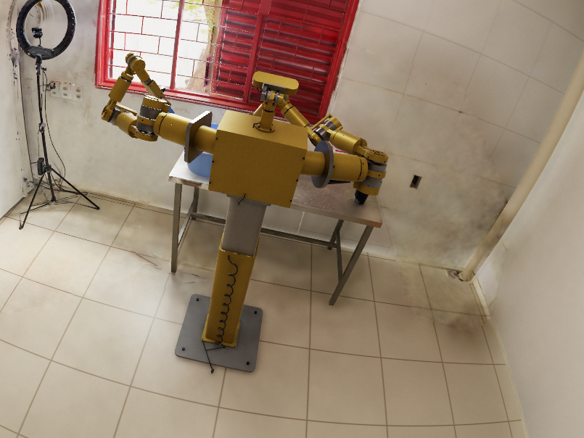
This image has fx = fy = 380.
Query: If you measured straight from the spot at pixel 218,177 to the black tripod ring light at 62,47 with a ruler, what would you get (m)?
Result: 1.43
Query: I want to know how far the spot at pixel 350,151 is from the camera. Give it in m.
Result: 1.49
Query: In three-dimensional space, how far apart are the spot at pixel 344,202 and the spot at pixel 321,51 (m)?
Result: 0.92
Query: quick q: the black tripod ring light at 62,47 under 0.7 meters from the cam? (Y/N)
Result: N
Query: Distance, the spot at pixel 324,20 to the spot at pixel 350,151 (m)?
Result: 1.03
Query: How far away from the viewer does the spot at pixel 321,51 sit (m)?
Result: 2.11
Query: ok so the spot at pixel 218,177 and the spot at pixel 324,20, which one is further away from the camera in this shot
Result: spot at pixel 324,20
Query: the depth at the spot at pixel 127,77 (m)?
Result: 1.43
